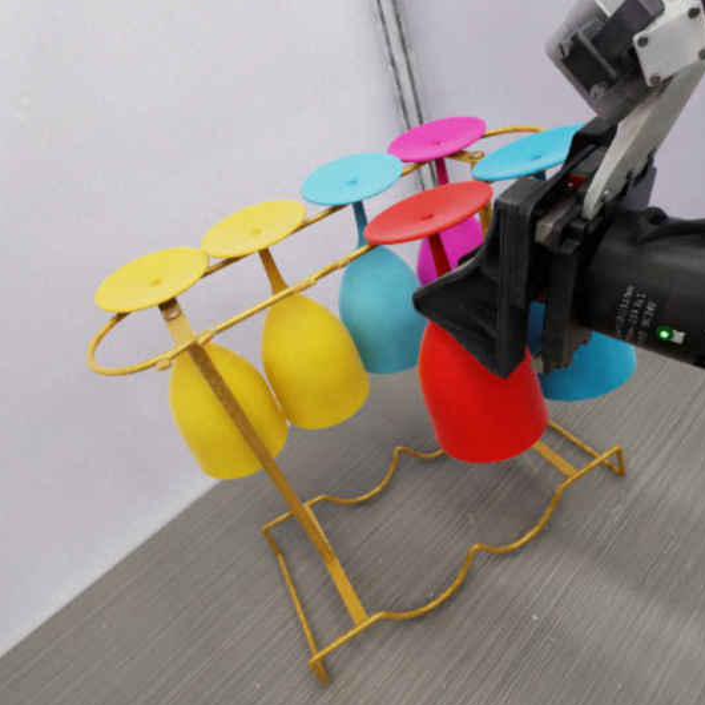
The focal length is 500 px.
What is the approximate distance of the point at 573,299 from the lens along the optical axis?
21.6cm

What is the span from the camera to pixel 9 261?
49.6 centimetres

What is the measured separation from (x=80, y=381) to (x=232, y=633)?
0.317m

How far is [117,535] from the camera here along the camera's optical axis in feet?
2.089

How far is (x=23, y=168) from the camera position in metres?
0.485

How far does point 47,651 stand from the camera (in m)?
0.542

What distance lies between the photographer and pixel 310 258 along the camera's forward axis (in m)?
0.713

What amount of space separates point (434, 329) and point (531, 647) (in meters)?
0.279

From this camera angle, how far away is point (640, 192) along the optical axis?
225 millimetres

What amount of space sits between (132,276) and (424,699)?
1.280 ft

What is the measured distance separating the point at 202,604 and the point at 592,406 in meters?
0.484

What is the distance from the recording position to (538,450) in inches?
19.17

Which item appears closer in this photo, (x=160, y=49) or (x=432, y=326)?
(x=432, y=326)

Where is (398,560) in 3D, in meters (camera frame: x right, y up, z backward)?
(0.046, -0.209, -0.493)

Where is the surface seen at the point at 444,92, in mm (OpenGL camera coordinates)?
(126, 351, -694)

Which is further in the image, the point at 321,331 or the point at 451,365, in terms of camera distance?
the point at 321,331

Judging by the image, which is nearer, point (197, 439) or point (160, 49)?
point (197, 439)
